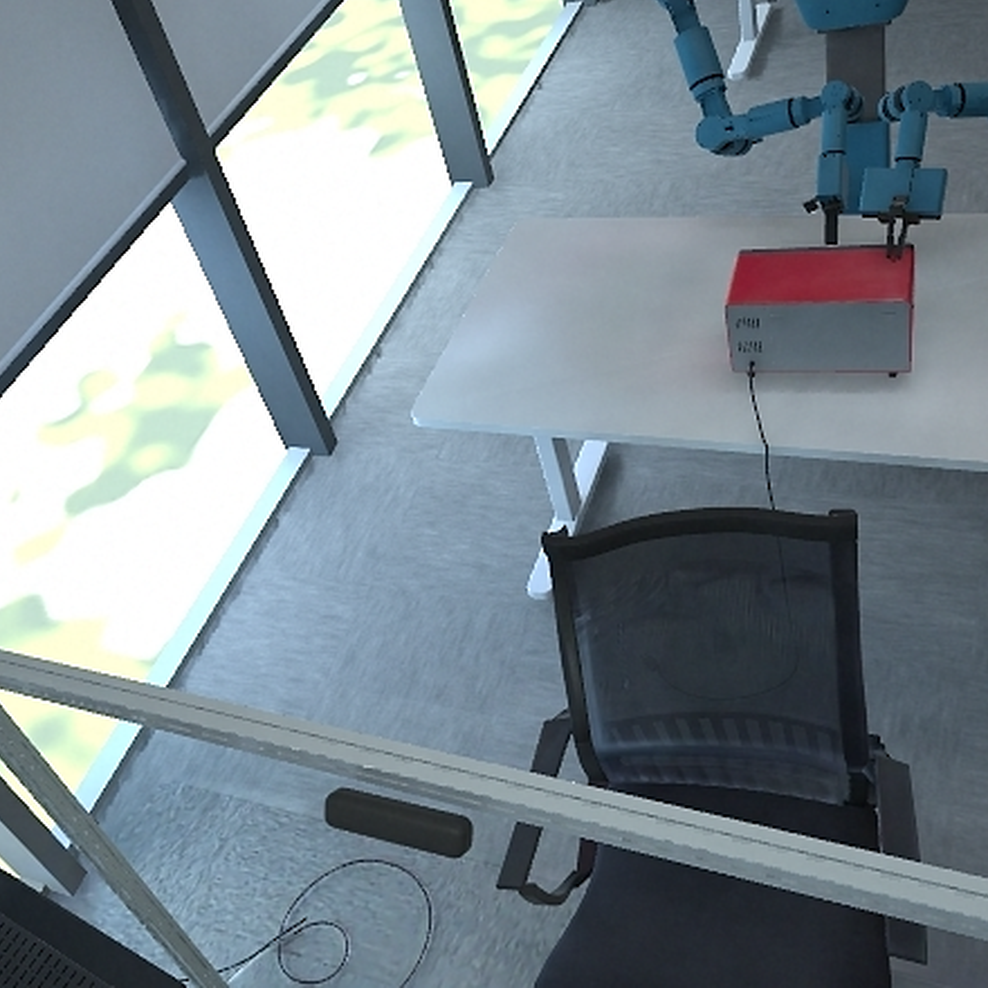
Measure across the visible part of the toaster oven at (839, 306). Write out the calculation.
Actual span: about 33.3 cm
Edges: (725, 306), (913, 306)
Apparent span = 913 - 725 = 188 px
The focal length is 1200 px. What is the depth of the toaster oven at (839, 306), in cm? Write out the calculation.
Distance from the camera = focal length * actual span / apparent span = 1200 * 33.3 / 188 = 212.6 cm
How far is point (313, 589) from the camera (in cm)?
338.0
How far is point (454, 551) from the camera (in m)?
3.332
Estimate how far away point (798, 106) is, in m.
2.530
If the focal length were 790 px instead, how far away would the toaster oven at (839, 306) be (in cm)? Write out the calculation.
Distance from the camera = focal length * actual span / apparent span = 790 * 33.3 / 188 = 139.9 cm
